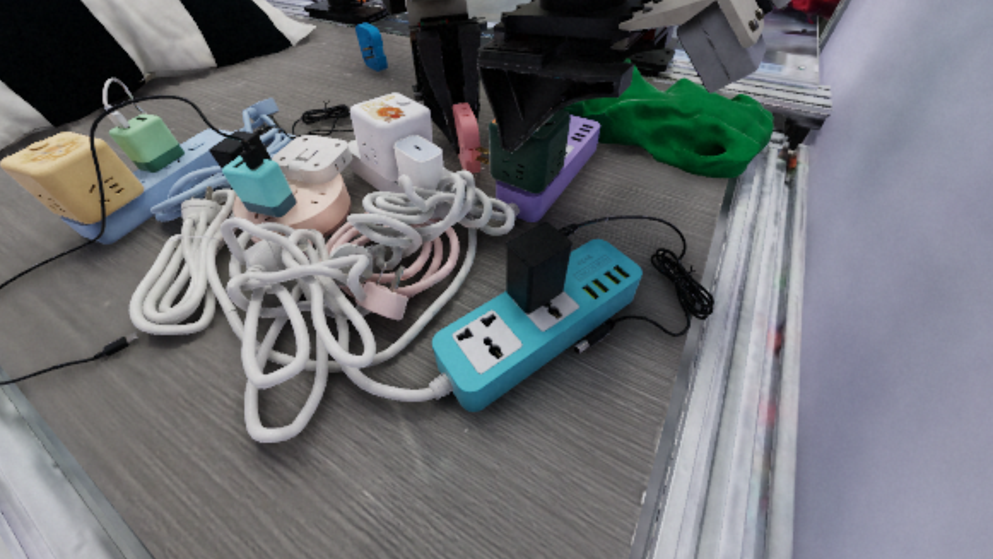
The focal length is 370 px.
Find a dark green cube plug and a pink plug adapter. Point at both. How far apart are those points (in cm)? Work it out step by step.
Dark green cube plug: at (534, 170), depth ≈ 32.0 cm
Pink plug adapter: at (472, 137), depth ≈ 37.5 cm
Offset in the image plane ≈ 7.0 cm
Depth offset = 37.5 - 32.0 = 5.5 cm
Distance = sqrt(offset in the image plane^2 + depth offset^2) = sqrt(7.0^2 + 5.5^2) = 8.9 cm
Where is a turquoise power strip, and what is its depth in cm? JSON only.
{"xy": [501, 351], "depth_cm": 23.6}
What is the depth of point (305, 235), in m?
0.311
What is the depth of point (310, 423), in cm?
24.0
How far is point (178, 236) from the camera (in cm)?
32.4
